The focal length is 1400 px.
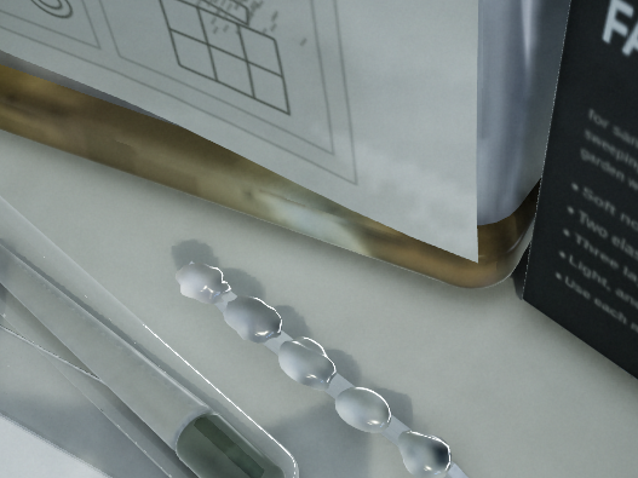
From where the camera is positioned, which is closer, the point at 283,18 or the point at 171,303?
the point at 283,18

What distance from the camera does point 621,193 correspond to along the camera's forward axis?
0.887ft

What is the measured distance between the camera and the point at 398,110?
0.916 feet

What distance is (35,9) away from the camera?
12.51 inches

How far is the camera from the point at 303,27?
27.6cm

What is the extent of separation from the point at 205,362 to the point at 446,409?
0.174 ft

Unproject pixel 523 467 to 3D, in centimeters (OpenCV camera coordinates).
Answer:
(4.2, 4.7, 28.7)

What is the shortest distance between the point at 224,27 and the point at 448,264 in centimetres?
7.2

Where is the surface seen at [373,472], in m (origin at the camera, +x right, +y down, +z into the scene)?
(0.011, 0.048, 0.286)

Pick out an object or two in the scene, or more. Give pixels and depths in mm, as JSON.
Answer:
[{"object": "thermometer", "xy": [133, 383], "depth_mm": 286}]

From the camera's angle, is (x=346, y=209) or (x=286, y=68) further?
(x=346, y=209)

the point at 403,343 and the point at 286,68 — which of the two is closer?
the point at 286,68

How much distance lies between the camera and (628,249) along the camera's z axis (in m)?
0.28

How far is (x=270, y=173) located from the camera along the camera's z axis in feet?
1.07

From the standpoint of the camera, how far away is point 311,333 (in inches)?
12.24

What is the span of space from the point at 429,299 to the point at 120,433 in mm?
76

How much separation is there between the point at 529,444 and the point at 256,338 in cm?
6.3

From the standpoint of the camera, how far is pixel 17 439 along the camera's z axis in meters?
0.30
